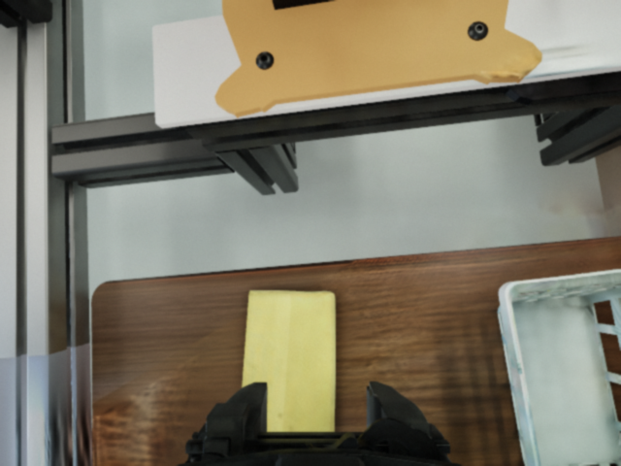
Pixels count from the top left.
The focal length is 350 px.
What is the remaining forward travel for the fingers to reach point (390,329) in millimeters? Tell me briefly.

Looks like 68 mm.

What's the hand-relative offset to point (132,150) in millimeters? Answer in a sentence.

It needs 127 mm left, 152 mm up and 49 mm forward.

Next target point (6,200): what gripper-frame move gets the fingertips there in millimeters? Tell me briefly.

Should be 220 mm left, 119 mm up and 58 mm forward.

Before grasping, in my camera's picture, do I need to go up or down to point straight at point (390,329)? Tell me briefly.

Up in the wrist-cam view.

